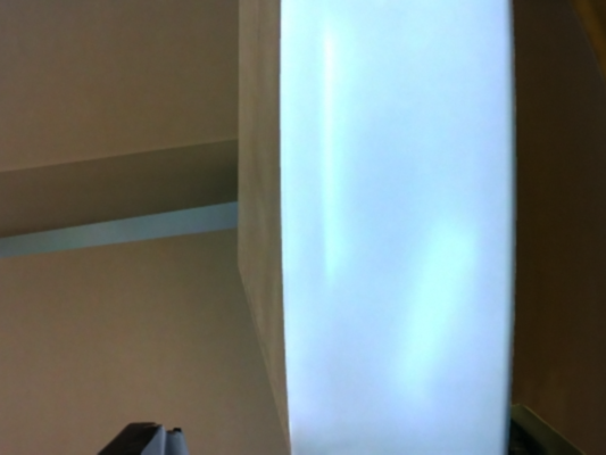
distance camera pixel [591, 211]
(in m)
approximately 0.113 meters
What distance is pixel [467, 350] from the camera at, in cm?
approximately 7.4 centimeters
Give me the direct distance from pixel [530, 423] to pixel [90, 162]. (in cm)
approximately 57.2 centimeters
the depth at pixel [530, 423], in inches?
approximately 3.4 inches
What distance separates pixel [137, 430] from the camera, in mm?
approximately 87 millimeters
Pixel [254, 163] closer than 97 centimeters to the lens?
yes
